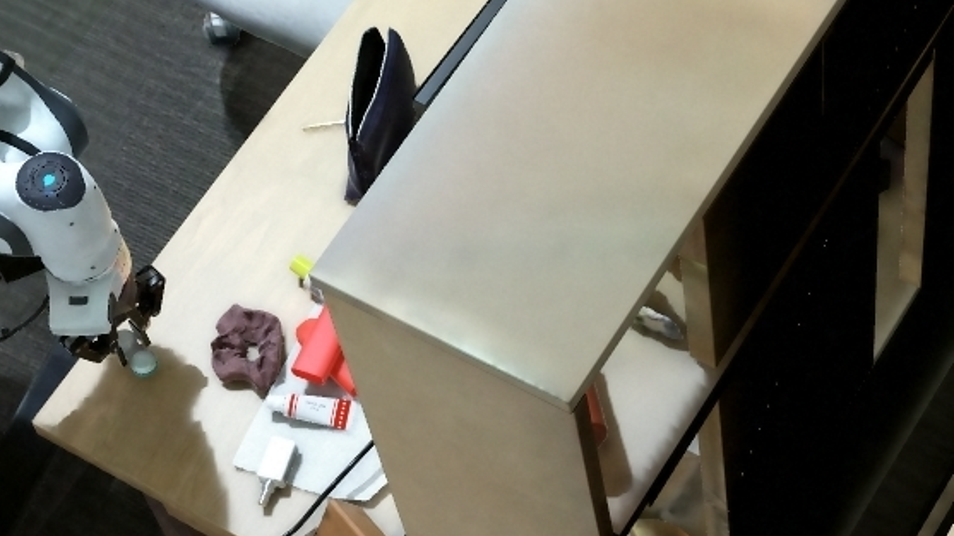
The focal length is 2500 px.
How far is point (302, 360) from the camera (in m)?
2.799
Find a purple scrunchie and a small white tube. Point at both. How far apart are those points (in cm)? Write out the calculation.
Purple scrunchie: pixel (259, 326), depth ~ 286.5 cm
Small white tube: pixel (305, 406), depth ~ 279.2 cm
Difference in the image plane ~ 10.6 cm
Depth difference = 286.5 - 279.2 = 7.3 cm
Total distance = sqrt(difference in the image plane**2 + depth difference**2) = sqrt(10.6**2 + 7.3**2) = 12.9 cm
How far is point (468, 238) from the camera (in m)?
1.996
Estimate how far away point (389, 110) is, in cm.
289.1
